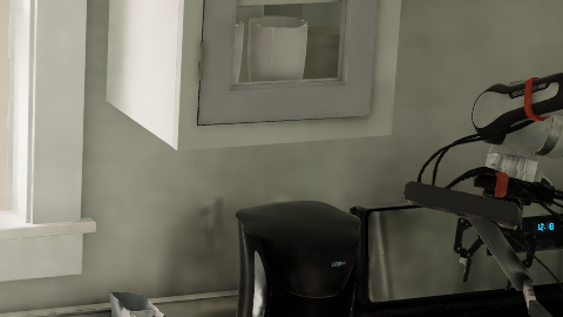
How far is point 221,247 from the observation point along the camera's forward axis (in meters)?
3.69

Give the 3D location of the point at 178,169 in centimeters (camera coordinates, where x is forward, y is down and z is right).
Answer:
(361.7, 1.9, -18.0)

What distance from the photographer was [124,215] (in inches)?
141.58

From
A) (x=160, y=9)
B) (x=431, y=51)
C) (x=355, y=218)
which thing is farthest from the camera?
(x=431, y=51)

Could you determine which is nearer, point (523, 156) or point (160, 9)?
point (160, 9)

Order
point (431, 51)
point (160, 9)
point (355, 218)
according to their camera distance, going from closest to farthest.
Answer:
point (160, 9), point (355, 218), point (431, 51)

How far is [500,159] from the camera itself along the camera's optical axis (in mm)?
3517

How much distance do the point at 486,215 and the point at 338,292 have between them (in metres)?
0.48

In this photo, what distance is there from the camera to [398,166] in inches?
149.83

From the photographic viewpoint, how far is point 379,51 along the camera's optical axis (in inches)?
131.88

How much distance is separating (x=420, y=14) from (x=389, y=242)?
1.369 ft

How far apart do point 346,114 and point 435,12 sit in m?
0.48

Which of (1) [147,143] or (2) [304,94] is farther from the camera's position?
(1) [147,143]

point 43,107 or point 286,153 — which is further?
point 286,153

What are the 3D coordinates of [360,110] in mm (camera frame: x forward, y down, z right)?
(3354, -77, 128)

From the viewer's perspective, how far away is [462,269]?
12.292 ft

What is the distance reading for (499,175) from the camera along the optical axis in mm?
3446

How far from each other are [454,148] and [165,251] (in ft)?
1.94

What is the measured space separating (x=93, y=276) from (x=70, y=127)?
282 mm

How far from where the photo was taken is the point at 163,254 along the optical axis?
3648 millimetres

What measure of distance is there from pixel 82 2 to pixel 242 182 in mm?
463

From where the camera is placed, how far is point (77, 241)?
3555 millimetres

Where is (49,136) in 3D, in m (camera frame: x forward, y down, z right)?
(3.481, -0.037, -0.391)
